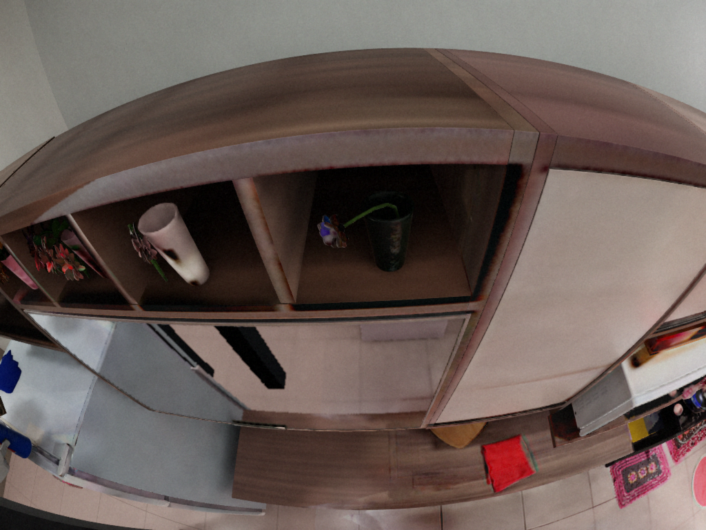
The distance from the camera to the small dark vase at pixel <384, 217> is 31.4 centimeters.
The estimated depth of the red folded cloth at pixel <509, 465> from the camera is 106.9 centimeters.
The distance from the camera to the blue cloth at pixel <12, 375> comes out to 60.0 centimeters.
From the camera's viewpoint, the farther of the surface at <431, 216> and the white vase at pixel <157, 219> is the surface at <431, 216>.
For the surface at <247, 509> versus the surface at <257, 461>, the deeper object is the surface at <247, 509>.
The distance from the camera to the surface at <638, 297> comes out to 30.9 centimeters.
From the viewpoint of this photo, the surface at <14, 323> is 55.0 centimeters away.
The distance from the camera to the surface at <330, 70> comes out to 30.8 centimeters.
